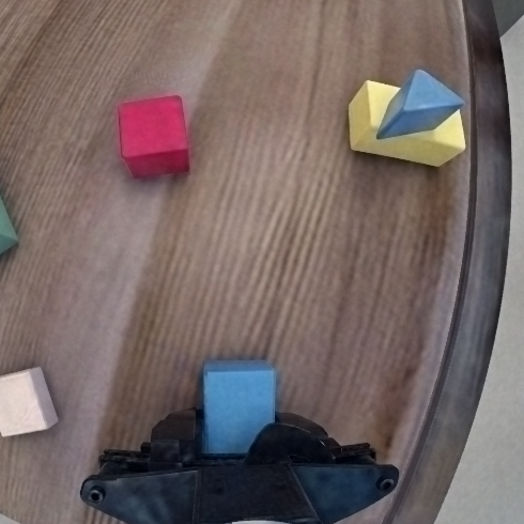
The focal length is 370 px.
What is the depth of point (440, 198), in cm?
18.7
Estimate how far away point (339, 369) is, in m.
0.17
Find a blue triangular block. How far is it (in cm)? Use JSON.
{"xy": [421, 95], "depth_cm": 13.0}
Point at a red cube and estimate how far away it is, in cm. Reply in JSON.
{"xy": [155, 121], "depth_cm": 15.8}
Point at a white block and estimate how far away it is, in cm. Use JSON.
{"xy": [12, 397], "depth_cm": 15.5}
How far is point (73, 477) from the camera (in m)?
0.17
